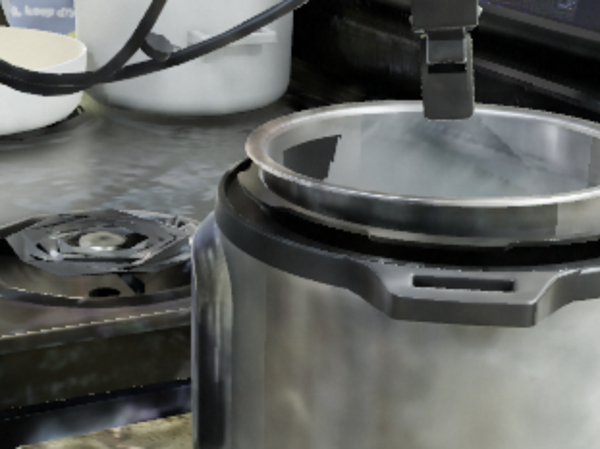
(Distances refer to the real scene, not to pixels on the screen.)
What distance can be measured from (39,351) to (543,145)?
0.32 m

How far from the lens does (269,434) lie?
0.58 meters

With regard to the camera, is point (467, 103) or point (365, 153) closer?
point (467, 103)

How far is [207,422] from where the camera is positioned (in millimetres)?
616

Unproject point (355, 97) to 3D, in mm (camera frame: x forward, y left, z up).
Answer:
(1377, -61, 138)

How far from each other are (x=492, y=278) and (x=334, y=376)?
0.08 metres

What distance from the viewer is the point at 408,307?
0.49m

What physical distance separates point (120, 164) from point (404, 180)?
1.590ft

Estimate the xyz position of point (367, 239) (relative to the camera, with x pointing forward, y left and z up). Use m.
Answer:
(0.541, -0.029, -0.007)

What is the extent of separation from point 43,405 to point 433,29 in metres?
0.37

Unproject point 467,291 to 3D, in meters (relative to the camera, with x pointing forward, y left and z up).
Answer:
(0.493, -0.065, -0.026)

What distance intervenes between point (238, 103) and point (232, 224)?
0.73 m

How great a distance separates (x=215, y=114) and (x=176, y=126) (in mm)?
41

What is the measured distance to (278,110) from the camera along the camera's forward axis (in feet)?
4.49

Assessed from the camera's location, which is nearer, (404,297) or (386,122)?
(404,297)

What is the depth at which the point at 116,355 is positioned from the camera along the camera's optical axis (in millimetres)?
786

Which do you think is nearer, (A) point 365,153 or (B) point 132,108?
(A) point 365,153

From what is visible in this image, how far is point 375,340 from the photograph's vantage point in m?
0.53

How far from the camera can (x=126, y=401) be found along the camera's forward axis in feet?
2.60

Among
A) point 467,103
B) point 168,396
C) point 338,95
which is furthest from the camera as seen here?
point 338,95

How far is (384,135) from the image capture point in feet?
2.32

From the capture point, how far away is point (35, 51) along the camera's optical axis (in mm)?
1375

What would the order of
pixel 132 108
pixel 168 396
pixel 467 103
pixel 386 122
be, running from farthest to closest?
pixel 132 108
pixel 168 396
pixel 386 122
pixel 467 103
